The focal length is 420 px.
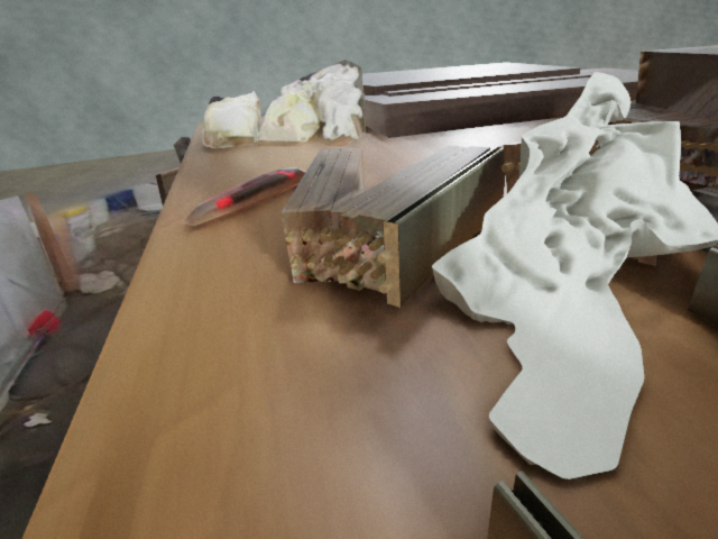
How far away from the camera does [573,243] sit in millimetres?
281

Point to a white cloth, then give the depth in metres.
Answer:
(582, 362), 0.227 metres

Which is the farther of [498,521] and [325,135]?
[325,135]

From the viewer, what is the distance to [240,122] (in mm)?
783

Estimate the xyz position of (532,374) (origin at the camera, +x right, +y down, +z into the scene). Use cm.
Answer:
(9.0, 5.4, 22.1)

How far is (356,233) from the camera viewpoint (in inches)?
11.30

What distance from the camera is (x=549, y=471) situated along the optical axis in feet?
0.565

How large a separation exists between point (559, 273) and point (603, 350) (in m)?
0.060

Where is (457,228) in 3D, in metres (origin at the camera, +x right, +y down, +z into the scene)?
(0.079, -0.033, 0.341)

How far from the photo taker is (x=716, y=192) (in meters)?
0.323

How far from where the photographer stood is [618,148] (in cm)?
28.8

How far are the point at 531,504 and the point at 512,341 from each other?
5.01 inches

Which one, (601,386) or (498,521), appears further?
(601,386)

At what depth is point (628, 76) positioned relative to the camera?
896mm

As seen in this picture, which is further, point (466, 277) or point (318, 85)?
point (318, 85)

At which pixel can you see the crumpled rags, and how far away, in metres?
[329, 98], 0.770 metres

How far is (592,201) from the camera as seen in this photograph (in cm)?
28.1

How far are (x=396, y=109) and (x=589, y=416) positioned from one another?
65.4cm
